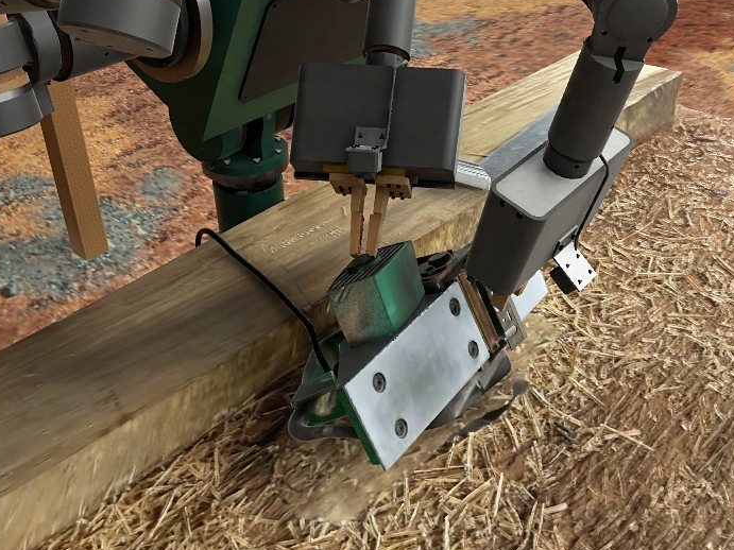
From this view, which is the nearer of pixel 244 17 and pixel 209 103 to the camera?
pixel 244 17

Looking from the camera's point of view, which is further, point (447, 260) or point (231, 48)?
point (231, 48)

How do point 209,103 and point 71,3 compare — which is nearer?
point 71,3

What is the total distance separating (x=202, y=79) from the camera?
3.262 ft

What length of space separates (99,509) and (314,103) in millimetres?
381

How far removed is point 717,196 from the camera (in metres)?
1.152

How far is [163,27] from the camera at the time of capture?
51.4 cm

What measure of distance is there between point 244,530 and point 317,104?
35.6 centimetres

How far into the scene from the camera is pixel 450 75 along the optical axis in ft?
2.442

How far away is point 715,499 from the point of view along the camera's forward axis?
2.348 ft

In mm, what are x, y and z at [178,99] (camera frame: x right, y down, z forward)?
(-217, -203, 1040)

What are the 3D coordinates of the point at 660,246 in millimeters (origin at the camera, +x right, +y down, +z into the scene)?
(349, -33, 1055)

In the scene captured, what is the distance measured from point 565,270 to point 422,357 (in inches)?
5.31

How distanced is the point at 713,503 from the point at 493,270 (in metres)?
0.269

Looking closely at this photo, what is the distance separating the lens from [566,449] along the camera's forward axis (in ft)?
2.544

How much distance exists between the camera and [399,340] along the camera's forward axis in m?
0.709

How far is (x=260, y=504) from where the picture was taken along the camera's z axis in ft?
2.392
